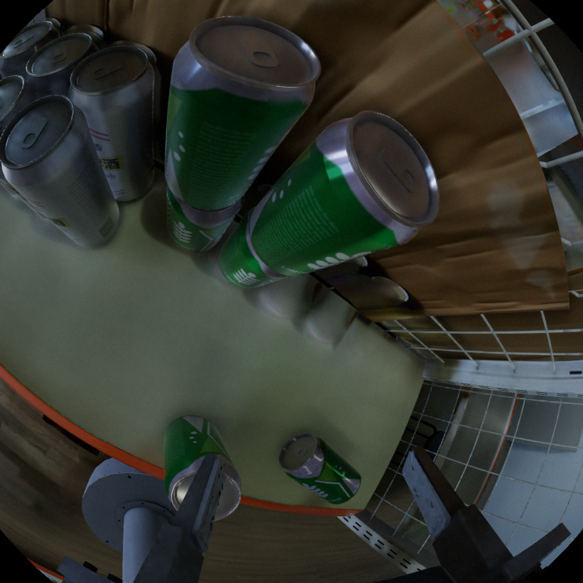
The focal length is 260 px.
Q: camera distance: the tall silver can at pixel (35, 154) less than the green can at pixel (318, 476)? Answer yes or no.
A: Yes
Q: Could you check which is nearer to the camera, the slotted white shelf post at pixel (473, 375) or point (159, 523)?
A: The slotted white shelf post at pixel (473, 375)
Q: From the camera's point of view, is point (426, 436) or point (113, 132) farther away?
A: Point (426, 436)
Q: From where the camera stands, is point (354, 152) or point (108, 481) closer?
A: Point (354, 152)
